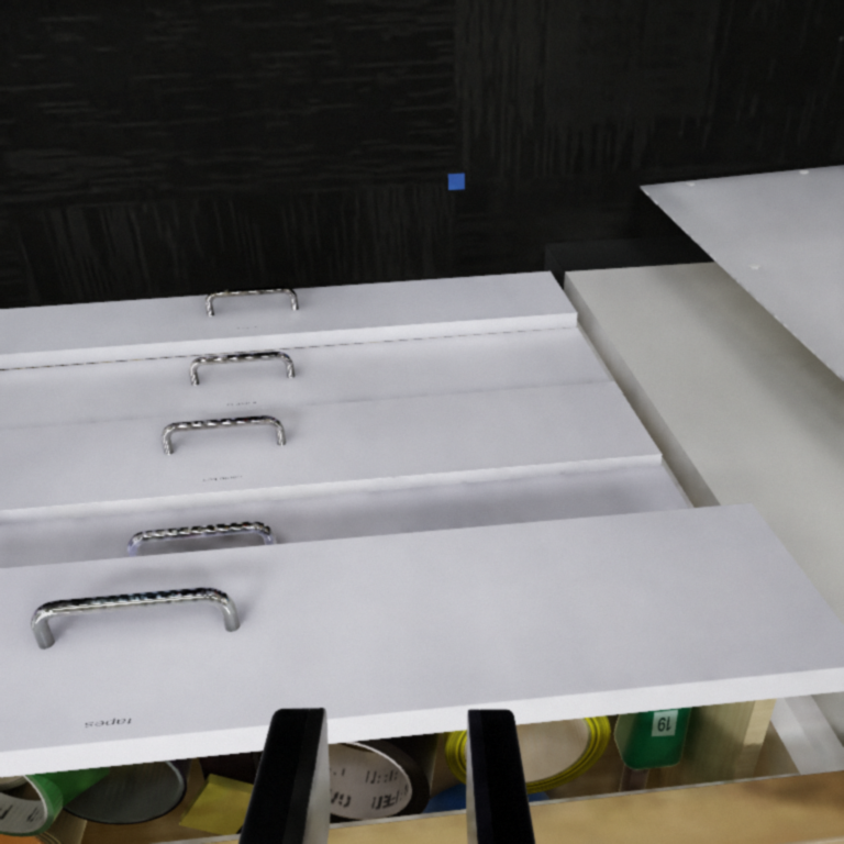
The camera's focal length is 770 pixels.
- Should the end effector go left or right so it's aligned with the spot at (607, 518)?
1) left
2) right
- 2
- Tell me whether the jaws would still fall short of the spot at (171, 562) once pushed 20cm along their axis.
1) No
2) Yes
- 2
- How far off is the spot at (574, 736) from the hand's fingertips?
1) 30.9cm
2) 44.2cm
- 2
- Quick check: fingertips to the spot at (607, 518), along the approach axis, how far?
1) 36.5cm
2) 10.7cm
3) 19.8cm
4) 5.8cm
- 1
